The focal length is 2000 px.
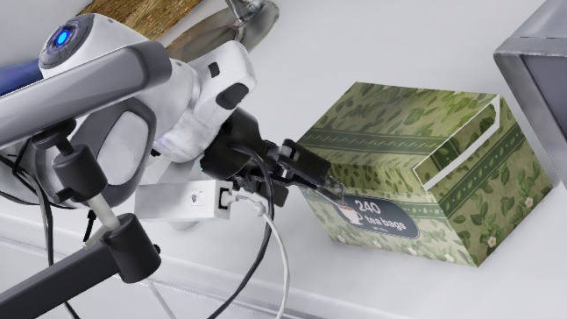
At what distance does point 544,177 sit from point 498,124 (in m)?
0.091

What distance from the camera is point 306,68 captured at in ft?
8.752

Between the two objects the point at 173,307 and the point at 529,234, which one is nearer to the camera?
the point at 529,234

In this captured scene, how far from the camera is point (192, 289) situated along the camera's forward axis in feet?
8.082

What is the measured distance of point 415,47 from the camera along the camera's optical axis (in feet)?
8.342

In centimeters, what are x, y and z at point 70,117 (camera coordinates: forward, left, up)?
(126.6, 13.5, 2.6)

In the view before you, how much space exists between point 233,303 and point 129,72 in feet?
3.761

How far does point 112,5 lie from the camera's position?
314.8cm

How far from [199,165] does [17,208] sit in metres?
0.894

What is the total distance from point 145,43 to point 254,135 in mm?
712

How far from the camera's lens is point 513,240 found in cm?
203.7

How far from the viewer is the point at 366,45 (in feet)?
8.625

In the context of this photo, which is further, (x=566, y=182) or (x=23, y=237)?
(x=23, y=237)

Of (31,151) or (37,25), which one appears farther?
(37,25)

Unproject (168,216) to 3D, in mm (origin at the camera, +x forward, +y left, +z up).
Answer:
(1944, 112, -56)

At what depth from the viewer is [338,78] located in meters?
2.588

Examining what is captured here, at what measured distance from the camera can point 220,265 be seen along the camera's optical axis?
2328 millimetres
